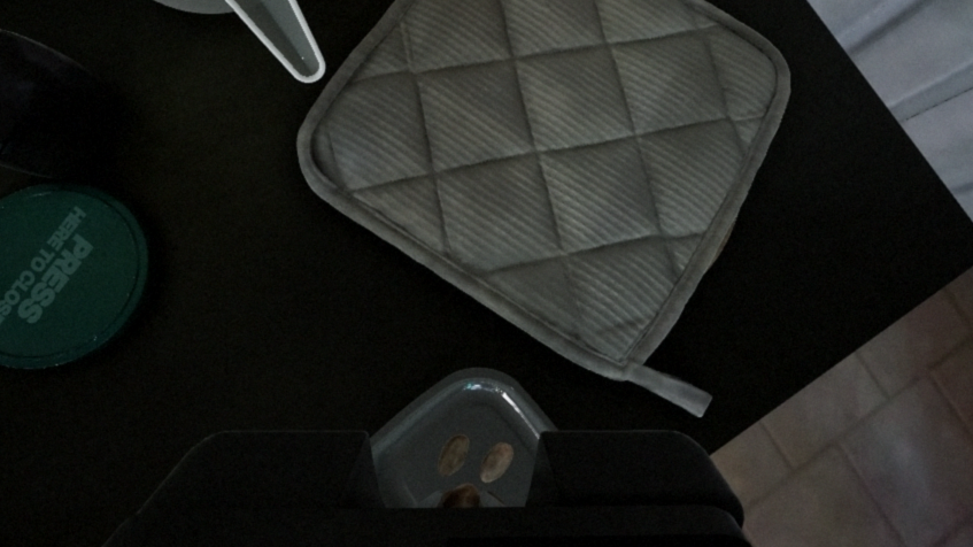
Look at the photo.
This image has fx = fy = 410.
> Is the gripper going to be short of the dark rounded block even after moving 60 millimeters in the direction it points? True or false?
True
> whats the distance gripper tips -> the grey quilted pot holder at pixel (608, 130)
181 millimeters away.
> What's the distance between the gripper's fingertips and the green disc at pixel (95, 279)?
I'd put it at 196 millimeters.
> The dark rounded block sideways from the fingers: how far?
My estimate is 182 millimeters left.
